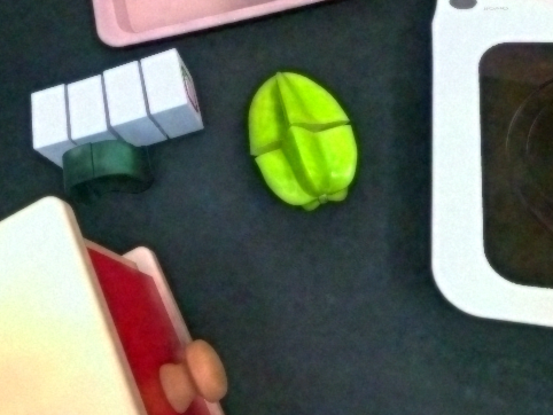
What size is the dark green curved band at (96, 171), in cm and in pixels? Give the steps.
True size ≈ 4.8 cm
Opposite edges: (64, 179), (148, 159)
Size in the image = √((148 - 64)² + (179 - 159)²) = 86 px
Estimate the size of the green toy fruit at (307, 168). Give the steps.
True size ≈ 4.5 cm
Opposite edges: (260, 169), (355, 167)
Size in the image = √((355 - 260)² + (169 - 167)²) = 95 px
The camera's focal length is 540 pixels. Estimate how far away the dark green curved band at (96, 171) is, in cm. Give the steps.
Distance = focal length × true size / size in the image = 540 × 4.8 / 86 = 30.1 cm
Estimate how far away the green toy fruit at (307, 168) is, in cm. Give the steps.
Distance = focal length × true size / size in the image = 540 × 4.5 / 95 = 25.6 cm
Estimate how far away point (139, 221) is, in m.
0.30
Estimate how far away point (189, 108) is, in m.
0.29
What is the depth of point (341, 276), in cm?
26.5
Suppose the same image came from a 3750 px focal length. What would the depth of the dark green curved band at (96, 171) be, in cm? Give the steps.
Distance = focal length × true size / size in the image = 3750 × 4.8 / 86 = 209.3 cm
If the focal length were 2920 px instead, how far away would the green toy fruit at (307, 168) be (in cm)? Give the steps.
Distance = focal length × true size / size in the image = 2920 × 4.5 / 95 = 138.3 cm
